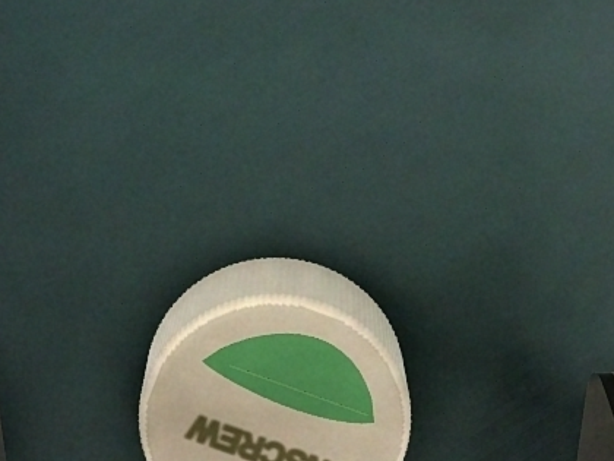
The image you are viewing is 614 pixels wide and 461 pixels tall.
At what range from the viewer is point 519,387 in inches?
6.57

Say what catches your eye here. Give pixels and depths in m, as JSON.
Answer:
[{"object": "white cylinder", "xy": [265, 353], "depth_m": 0.150}]

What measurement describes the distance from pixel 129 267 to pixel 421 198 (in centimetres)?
3.6

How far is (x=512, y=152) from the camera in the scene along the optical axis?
159 millimetres

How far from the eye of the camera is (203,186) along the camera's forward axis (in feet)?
0.522

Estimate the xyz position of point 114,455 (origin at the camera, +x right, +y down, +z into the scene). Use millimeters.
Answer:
(-24, 28, 168)

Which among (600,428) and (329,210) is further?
(329,210)

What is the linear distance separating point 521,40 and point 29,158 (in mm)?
59

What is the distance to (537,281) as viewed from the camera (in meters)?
0.163

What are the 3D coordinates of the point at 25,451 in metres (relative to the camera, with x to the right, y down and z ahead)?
(-0.035, 0.028, 0.168)

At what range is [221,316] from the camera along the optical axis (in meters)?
0.148

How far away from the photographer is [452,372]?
166 mm

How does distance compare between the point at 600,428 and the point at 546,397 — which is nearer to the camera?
the point at 600,428

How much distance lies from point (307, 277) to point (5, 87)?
41 millimetres

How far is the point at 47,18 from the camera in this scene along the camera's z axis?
0.153 metres

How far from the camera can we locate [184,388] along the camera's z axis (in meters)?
0.151

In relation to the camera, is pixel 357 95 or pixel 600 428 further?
pixel 357 95
